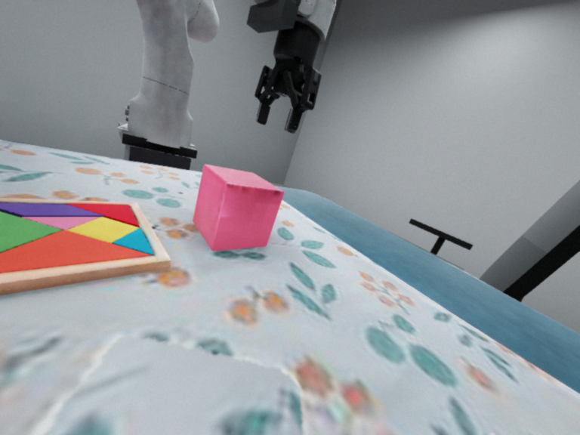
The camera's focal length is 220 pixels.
Give me the width of the pink cube at (251, 220), please.
a: 0.09 m
b: 0.05 m

a

Please report the distance between the lens and the puzzle tray at (57, 274).
a: 0.29 m
b: 0.13 m

b

distance from camera to the pink cube at (251, 220)?
a: 0.23 m
b: 0.06 m
c: 0.47 m
d: 0.12 m

a

